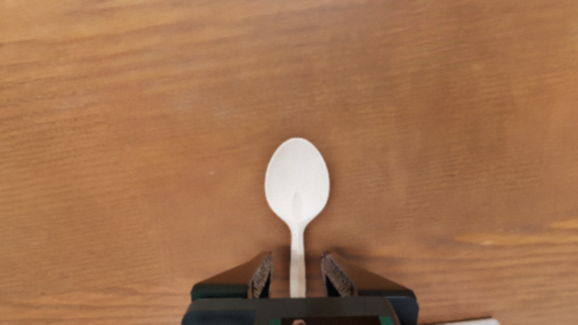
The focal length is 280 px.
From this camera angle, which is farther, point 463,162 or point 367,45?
point 463,162

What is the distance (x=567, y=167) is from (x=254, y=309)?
0.20 metres

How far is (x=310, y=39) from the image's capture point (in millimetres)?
141

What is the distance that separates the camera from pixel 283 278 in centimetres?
21.8

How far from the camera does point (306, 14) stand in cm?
13.6

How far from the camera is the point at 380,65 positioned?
0.15 meters

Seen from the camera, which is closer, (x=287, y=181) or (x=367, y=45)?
(x=367, y=45)

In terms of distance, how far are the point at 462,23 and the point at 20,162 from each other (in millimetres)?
258

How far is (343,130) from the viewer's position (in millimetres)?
162

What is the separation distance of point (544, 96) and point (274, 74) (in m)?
0.14

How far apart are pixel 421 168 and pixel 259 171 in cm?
9.9

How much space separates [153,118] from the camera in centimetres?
16.0

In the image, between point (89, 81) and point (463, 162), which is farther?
point (463, 162)

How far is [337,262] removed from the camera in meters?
0.14

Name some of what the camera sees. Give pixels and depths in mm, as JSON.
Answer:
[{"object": "white spoon", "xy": [299, 189], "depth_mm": 177}]

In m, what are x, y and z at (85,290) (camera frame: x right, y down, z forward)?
(-0.161, 0.101, 0.225)

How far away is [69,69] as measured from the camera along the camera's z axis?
5.81 inches

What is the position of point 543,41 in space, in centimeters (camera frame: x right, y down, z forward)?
(12.6, -6.0, 14.1)
